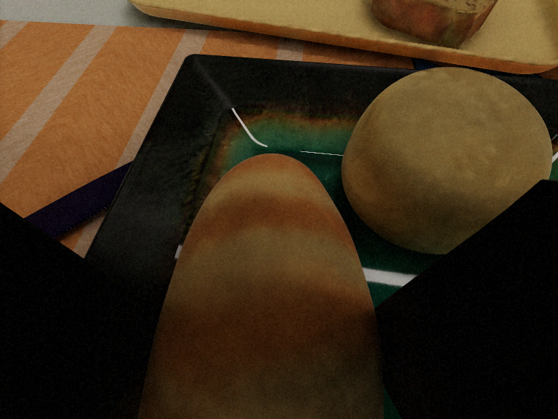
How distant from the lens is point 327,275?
0.068 meters

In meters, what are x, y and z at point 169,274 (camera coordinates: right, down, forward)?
(-0.037, 0.022, 0.093)

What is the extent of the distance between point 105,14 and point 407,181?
10.18 inches

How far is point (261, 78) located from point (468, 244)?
0.395 ft

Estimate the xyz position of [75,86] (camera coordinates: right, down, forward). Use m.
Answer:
(-0.123, -0.074, 0.165)

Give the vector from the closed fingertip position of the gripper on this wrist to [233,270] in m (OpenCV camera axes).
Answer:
(-0.007, -0.012, -0.014)

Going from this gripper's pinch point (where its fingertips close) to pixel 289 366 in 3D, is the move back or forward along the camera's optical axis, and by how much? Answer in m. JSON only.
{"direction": "back", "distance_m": 0.026}

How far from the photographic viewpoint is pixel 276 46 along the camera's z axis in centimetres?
18.3

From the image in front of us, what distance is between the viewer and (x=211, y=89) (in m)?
0.133

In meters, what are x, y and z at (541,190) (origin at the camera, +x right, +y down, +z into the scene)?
(0.029, -0.002, 0.030)

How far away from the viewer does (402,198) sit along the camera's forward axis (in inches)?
3.22

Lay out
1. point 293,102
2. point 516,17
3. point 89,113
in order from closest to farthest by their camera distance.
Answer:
point 293,102 < point 89,113 < point 516,17

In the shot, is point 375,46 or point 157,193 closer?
point 157,193

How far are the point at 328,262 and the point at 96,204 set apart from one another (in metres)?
0.107

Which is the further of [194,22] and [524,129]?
[194,22]

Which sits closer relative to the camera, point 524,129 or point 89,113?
point 524,129

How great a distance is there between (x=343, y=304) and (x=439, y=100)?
0.231 ft

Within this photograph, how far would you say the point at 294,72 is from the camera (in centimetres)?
13.1

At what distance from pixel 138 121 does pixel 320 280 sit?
138 mm

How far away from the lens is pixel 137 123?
0.149 meters

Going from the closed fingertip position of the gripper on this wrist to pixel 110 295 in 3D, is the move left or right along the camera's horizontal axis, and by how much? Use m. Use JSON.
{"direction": "left", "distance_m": 0.032}

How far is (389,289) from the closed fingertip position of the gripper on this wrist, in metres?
0.047

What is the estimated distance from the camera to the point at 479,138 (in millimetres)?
80

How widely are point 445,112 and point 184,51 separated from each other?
16.8cm

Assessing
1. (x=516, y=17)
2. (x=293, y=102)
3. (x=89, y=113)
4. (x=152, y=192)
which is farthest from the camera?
(x=516, y=17)

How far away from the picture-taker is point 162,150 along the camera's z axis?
0.109m

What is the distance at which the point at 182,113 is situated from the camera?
0.120 meters
